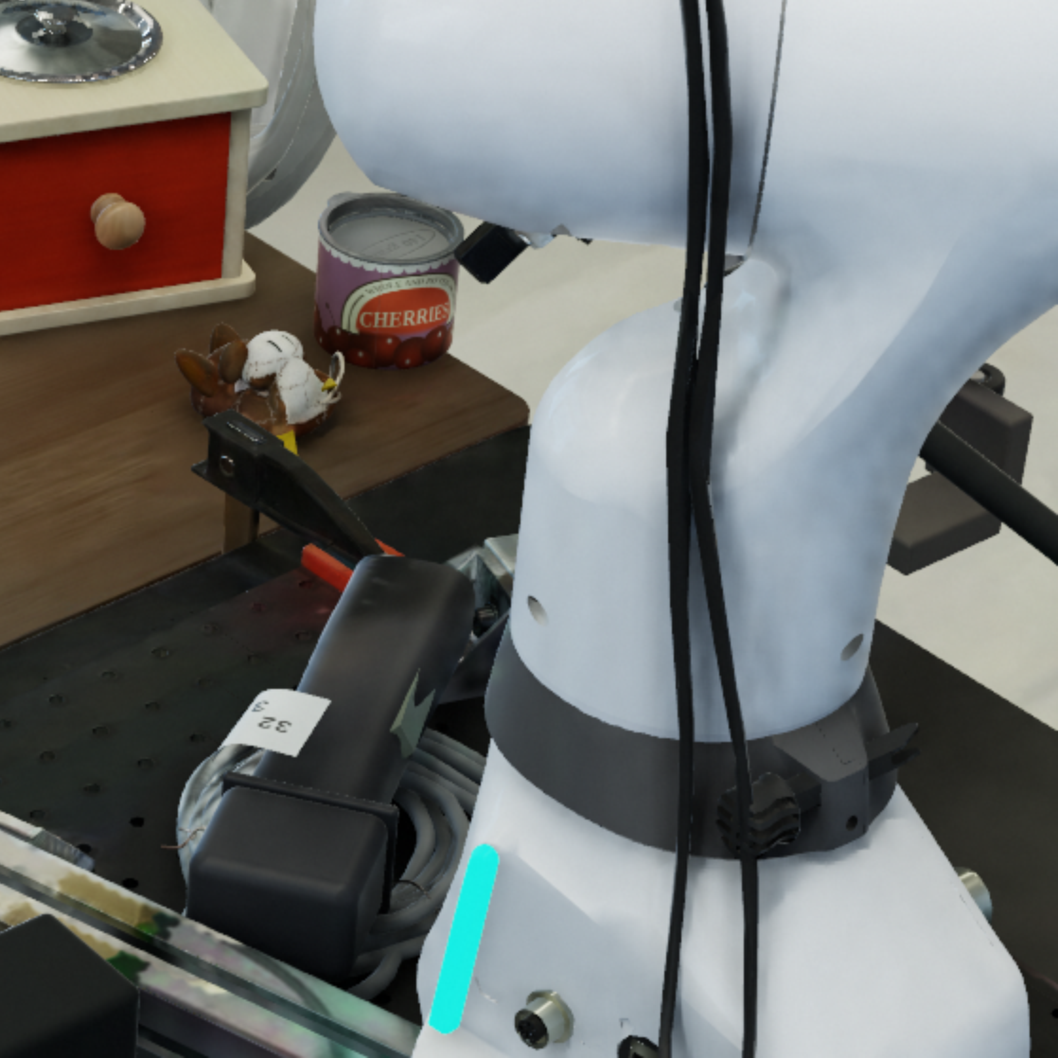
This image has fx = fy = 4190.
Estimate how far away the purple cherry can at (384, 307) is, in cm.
187.2
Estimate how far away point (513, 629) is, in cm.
127.3
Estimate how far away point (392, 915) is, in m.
1.422
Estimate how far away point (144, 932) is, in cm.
137.2
